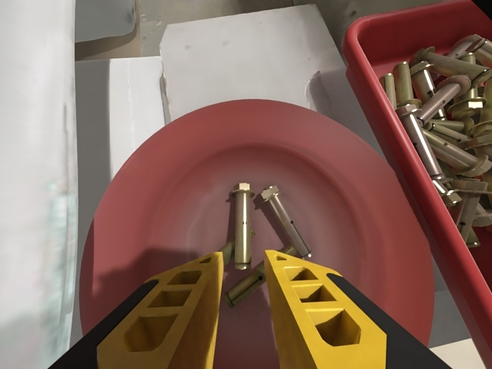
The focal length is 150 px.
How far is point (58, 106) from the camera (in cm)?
7.8
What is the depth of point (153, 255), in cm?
10.0
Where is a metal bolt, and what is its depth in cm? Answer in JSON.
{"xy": [243, 204], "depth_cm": 11.0}
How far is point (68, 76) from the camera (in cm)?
8.6
